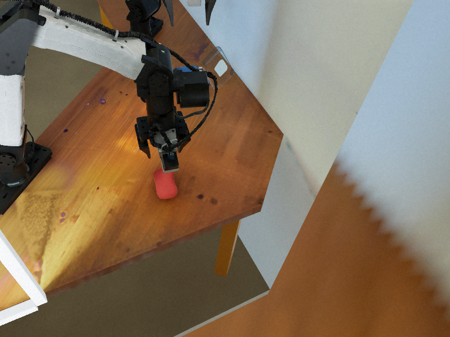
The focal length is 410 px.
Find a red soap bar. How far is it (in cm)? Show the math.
Pixel: (167, 179)
Edges: (155, 185), (174, 181)
Size in pixels = sqrt((174 - 155)**2 + (185 - 181)**2) = 19 px
True size ~ 4.5 cm
Depth = focal length * true size / size in pixels = 410 * 4.5 / 19 = 97.1 cm
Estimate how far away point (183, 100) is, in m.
0.81
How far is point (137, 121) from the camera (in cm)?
89.0
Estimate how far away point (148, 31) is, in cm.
129.0
